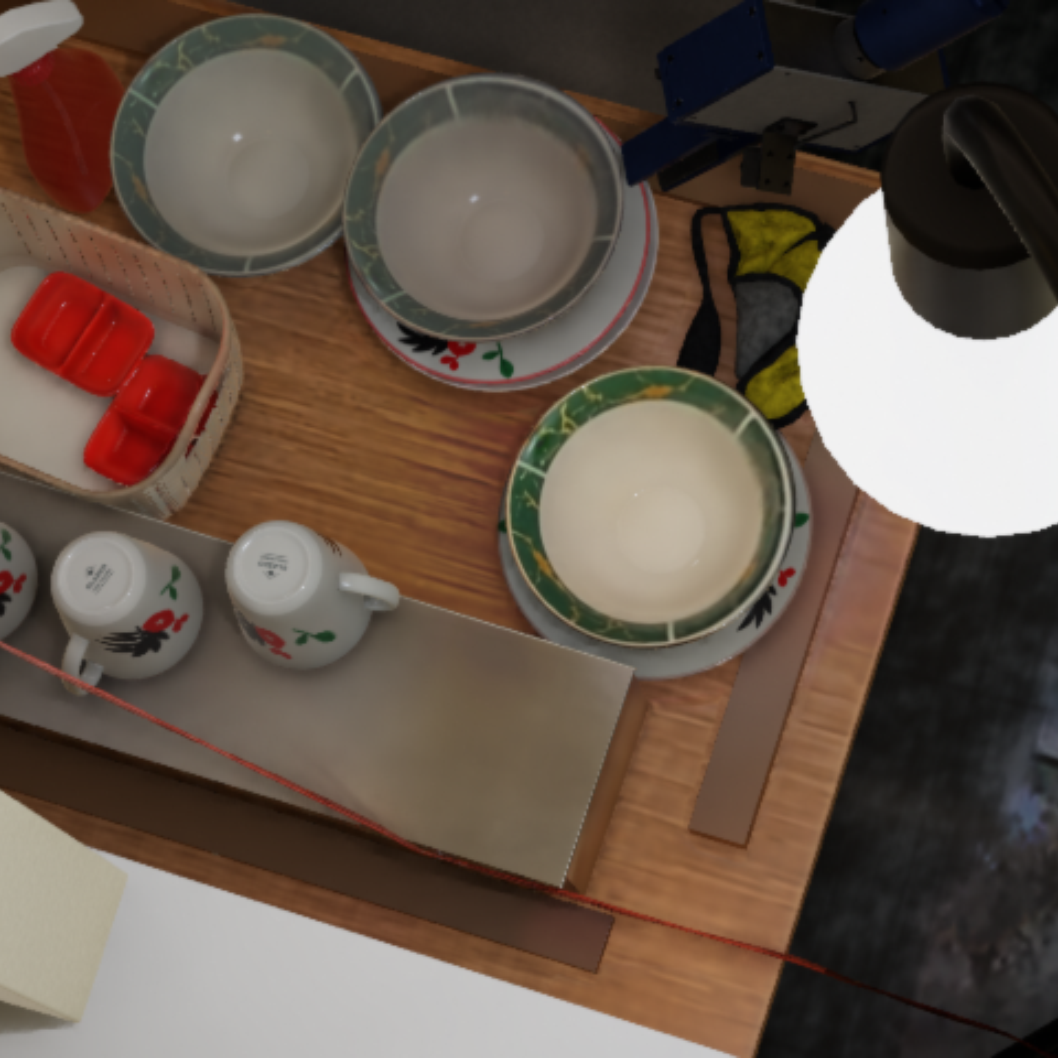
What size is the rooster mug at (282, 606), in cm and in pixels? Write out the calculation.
Real size ≈ 7.9 cm
Edges: (249, 641), (343, 546)
Size in the image = sqrt((343 - 249)^2 + (641 - 546)^2) = 134 px
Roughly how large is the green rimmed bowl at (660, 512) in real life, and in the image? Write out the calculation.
Real size ≈ 17.6 cm
Edges: (504, 508), (795, 508)
Size in the image = 795 - 504 = 291 px
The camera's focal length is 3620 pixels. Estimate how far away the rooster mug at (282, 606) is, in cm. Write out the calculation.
Depth = focal length * real size / size in the image = 3620 * 7.9 / 134 = 213.4 cm
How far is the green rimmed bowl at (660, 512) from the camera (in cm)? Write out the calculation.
Depth = focal length * real size / size in the image = 3620 * 17.6 / 291 = 218.9 cm
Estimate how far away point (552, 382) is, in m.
2.292
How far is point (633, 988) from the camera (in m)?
2.190
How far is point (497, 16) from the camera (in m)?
2.712
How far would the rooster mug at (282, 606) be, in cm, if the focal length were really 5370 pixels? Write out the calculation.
Depth = focal length * real size / size in the image = 5370 * 7.9 / 134 = 316.6 cm
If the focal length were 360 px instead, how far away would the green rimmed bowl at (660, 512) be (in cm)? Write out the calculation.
Depth = focal length * real size / size in the image = 360 * 17.6 / 291 = 21.8 cm
